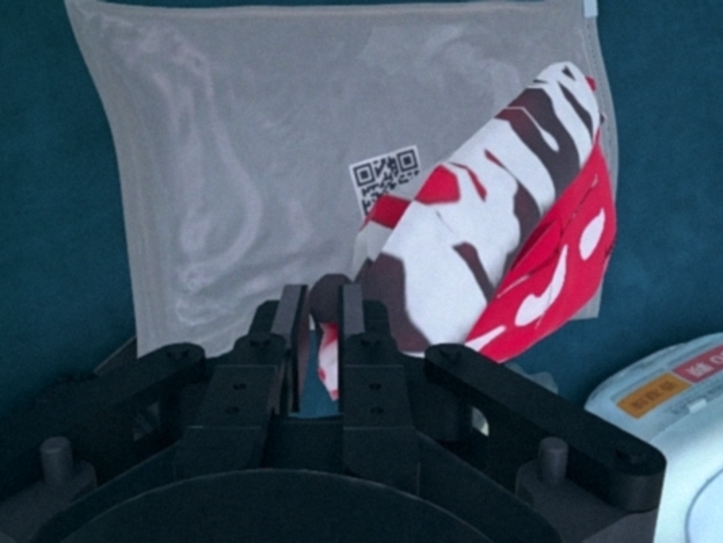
the spot at 307,295 camera depth: 8.2 inches
nearer to lens (the spot at 478,259 / the spot at 514,470): The spot at 514,470
range the spot at 307,295 to the spot at 514,470: 3.3 inches
distance camera to the spot at 597,474: 5.0 inches
the spot at 408,278 depth estimate: 9.2 inches
lens-to-spot at 566,116 distance: 13.3 inches
direct distance the spot at 597,474–the spot at 478,259: 4.9 inches
